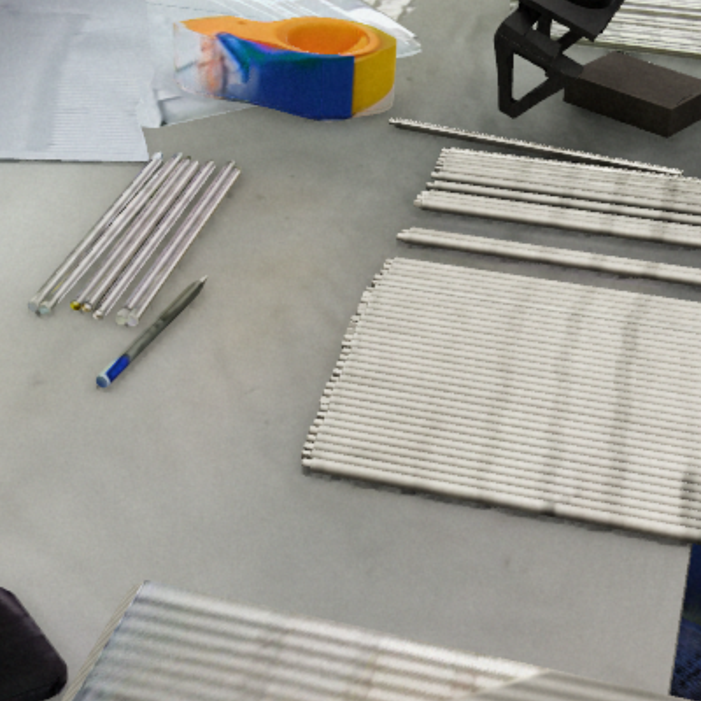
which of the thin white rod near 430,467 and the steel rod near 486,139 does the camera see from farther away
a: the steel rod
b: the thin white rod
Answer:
a: the steel rod
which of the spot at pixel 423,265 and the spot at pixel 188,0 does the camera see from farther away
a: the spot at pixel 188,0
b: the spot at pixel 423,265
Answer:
a: the spot at pixel 188,0
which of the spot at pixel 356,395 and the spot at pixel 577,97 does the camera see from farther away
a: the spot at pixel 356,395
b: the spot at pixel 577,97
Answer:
b: the spot at pixel 577,97
